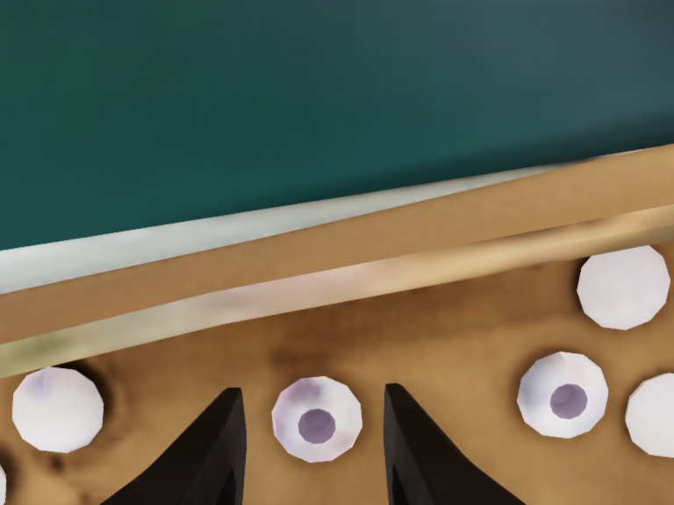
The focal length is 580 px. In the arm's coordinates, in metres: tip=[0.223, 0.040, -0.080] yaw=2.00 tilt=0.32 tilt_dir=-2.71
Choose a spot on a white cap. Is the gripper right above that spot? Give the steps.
White cap: at (616, 284)
Where the gripper would land: (314, 399)
Error right in the image: about 0.061 m
Error up in the image: about 0.021 m
Image right, in the arm's axes = (cos(yaw), sin(yaw)) = (cos(2.00), sin(2.00)) = (-0.416, 0.909)
Image up, in the arm's axes = (-sin(yaw), cos(yaw)) = (-0.909, -0.416)
Move = error right * image right + error up * image up = 0.061 * (-0.416, 0.909) + 0.021 * (-0.909, -0.416) = (-0.044, 0.047) m
New position = tip + move = (0.223, 0.040) + (-0.044, 0.047) = (0.179, 0.087) m
Distance to move = sqrt((-0.044)^2 + 0.047^2) = 0.064 m
Lined up (within 0.02 m)? 0.064 >= 0.02, so no
